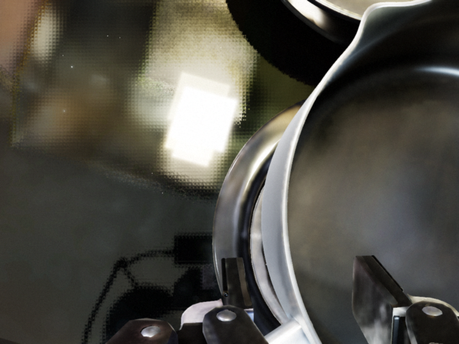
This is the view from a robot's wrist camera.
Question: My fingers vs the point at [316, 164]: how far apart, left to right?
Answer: 3.4 cm right

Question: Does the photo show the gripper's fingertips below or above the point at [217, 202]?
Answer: below

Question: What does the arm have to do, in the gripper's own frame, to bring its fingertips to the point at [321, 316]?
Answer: 3.3 cm right, 6.5 cm down, 9.2 cm forward

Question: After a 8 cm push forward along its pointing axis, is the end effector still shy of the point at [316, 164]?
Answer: yes

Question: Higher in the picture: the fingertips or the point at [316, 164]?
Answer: the point at [316, 164]

